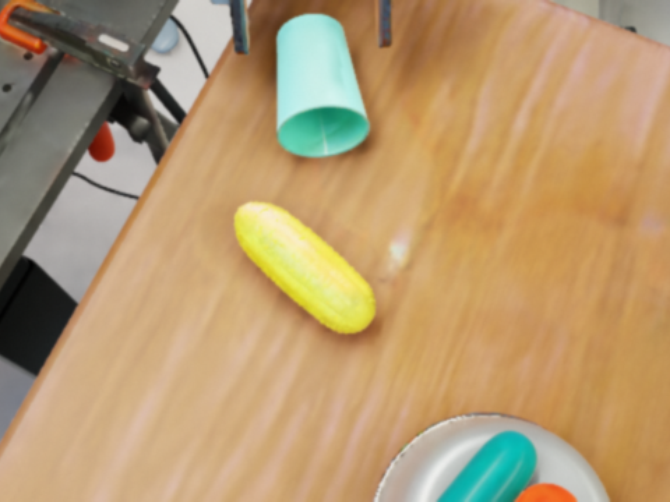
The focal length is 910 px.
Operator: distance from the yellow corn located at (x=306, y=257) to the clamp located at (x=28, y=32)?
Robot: 249 mm.
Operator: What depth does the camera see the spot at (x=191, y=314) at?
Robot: 478 mm.
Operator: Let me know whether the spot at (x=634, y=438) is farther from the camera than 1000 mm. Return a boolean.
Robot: False
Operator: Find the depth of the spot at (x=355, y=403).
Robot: 463 mm.
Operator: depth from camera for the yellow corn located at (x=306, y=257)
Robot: 455 mm.
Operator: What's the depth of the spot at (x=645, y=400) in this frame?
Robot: 466 mm.
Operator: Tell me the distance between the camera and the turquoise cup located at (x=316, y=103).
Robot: 466 mm.
